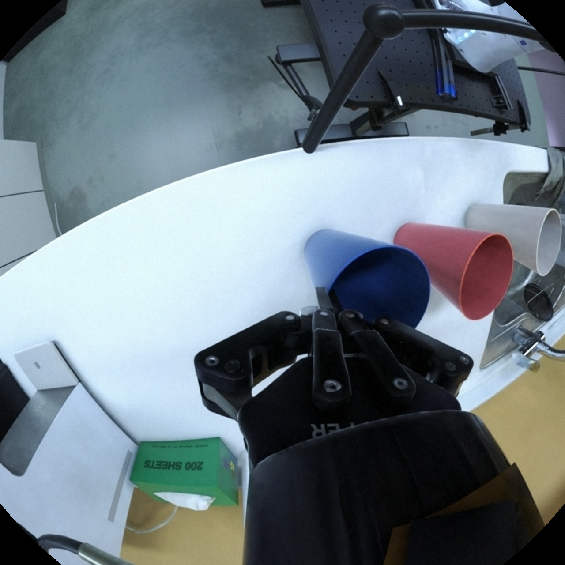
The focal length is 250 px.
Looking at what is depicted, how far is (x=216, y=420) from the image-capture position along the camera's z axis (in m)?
0.41

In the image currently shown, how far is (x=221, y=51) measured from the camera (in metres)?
0.79

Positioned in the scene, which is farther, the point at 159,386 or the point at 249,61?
the point at 249,61

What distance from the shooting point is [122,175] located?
3.117 feet

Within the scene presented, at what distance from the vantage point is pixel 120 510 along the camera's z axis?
10.06 inches

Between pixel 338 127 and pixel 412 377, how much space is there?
3.836ft

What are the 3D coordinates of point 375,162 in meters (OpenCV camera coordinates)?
(0.120, -0.155, 0.279)

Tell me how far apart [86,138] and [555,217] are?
1.67 meters

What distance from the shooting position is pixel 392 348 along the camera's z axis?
0.12 meters

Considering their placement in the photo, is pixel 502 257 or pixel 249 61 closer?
pixel 502 257

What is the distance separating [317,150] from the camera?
10.55 inches

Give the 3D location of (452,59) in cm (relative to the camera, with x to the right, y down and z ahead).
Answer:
(35.5, -46.6, 27.4)

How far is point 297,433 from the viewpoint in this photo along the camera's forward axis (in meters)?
0.06

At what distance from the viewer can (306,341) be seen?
12.4 cm

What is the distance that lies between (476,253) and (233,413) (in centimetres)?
30.4

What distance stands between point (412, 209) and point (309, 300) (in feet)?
0.65

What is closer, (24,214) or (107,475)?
(107,475)
